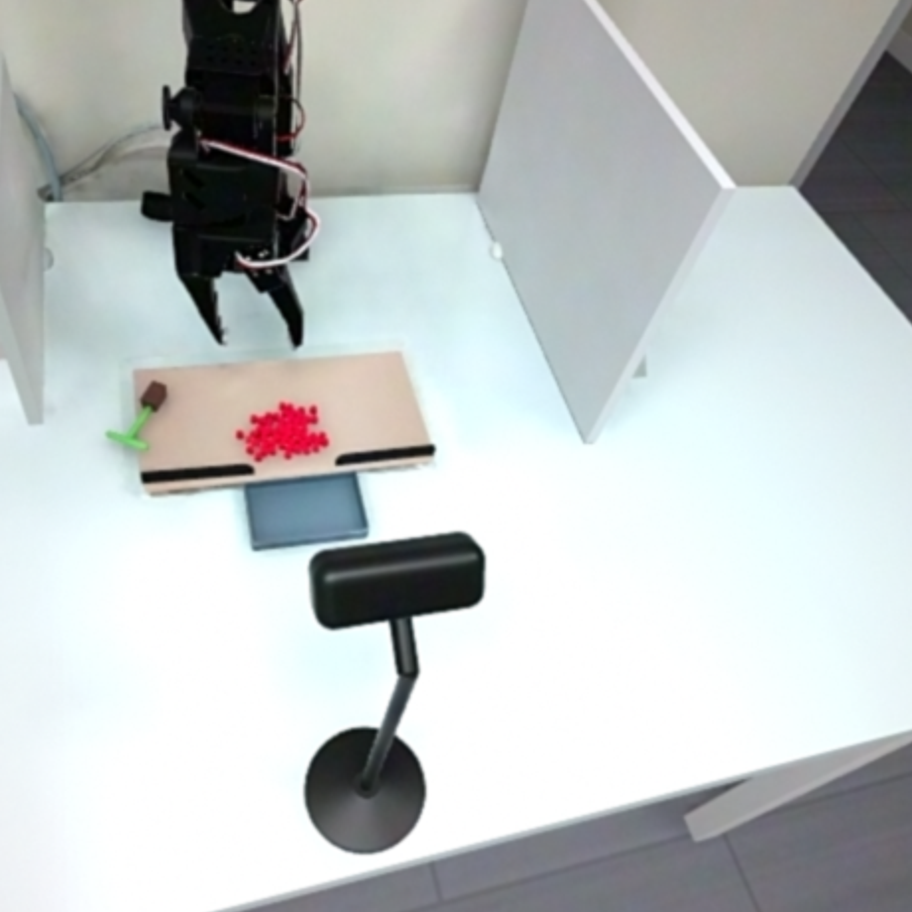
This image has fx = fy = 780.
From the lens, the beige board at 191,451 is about 56 cm away.
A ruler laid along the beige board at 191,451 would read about 21 cm.
